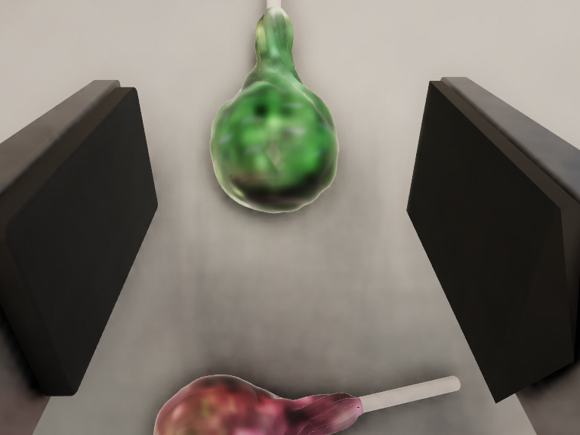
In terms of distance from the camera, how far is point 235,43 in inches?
4.53

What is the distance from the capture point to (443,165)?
6.4 cm

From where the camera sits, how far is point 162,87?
0.374 feet

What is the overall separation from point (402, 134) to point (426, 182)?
0.047 metres

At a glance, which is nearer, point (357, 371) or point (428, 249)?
point (428, 249)

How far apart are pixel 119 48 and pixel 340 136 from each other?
63mm

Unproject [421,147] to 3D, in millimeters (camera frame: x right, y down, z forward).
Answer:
(22, -12, 73)

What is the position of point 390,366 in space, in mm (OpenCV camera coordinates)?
(25, 38, 113)

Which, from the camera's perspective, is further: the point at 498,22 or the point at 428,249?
the point at 498,22

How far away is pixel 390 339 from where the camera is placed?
113 mm

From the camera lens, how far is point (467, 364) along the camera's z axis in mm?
113

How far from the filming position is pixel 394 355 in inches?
4.44

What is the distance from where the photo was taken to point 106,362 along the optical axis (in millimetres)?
111

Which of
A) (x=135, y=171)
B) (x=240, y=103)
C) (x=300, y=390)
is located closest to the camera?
(x=135, y=171)

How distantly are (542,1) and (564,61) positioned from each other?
0.017 metres

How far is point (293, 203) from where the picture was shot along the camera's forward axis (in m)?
0.094

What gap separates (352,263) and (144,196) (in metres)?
0.059
